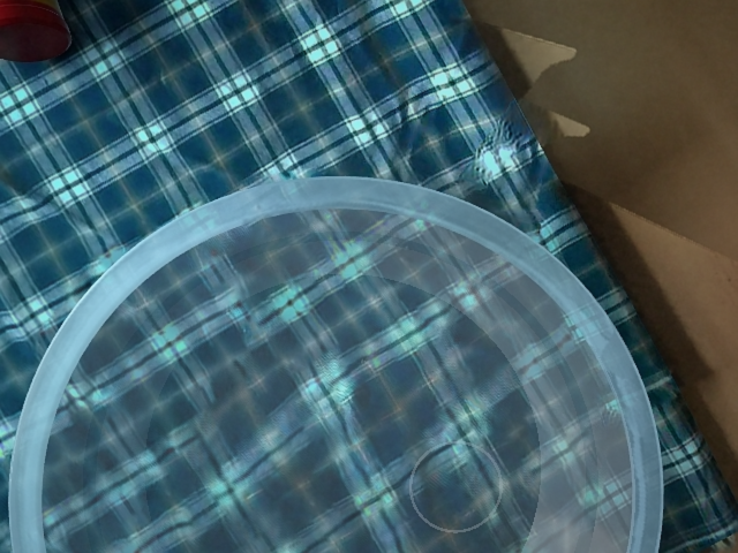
**Question:** please estimate depth for pixel <84, 144>
**Answer:** Approximately 0.195 m.

**Question:** Distance, pixel <13, 245> to pixel <683, 445>?
**Answer:** Approximately 0.289 m.

**Question:** Length of the straight line joining pixel <108, 234> and pixel <173, 181>?
**Answer:** Approximately 0.034 m.

**Question:** Give me the depth of pixel <688, 439>.
**Answer:** Approximately 0.202 m.

**Question:** Is pixel <108, 234> nearer than 0.3 m to the camera or not?
**Answer:** Yes.

